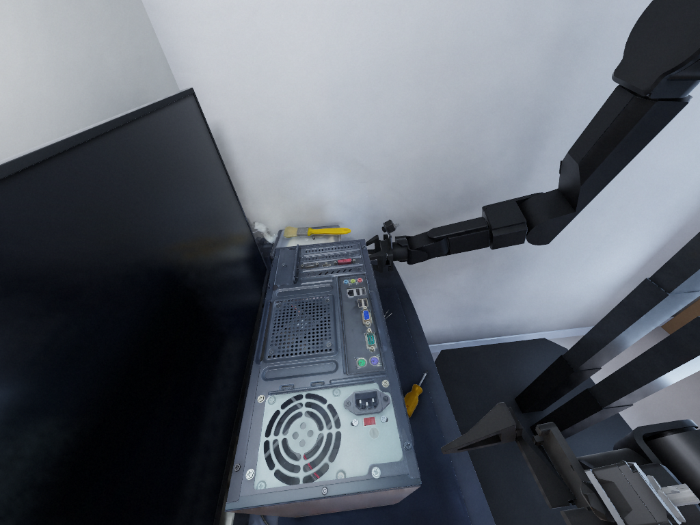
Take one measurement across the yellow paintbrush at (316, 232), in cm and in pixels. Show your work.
Actual size: about 19.2 cm
Edge pixels: (284, 232), (350, 232)
Size in the image = 350 - 284 = 66 px
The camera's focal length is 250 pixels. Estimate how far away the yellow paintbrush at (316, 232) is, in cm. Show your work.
Distance = focal length * actual size / size in the image = 250 * 19.2 / 66 = 72.7 cm
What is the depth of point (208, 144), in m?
0.449
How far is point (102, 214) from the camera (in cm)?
22.9
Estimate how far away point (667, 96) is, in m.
0.376
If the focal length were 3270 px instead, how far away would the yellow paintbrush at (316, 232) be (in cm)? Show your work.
Distance = focal length * actual size / size in the image = 3270 * 19.2 / 66 = 951.3 cm
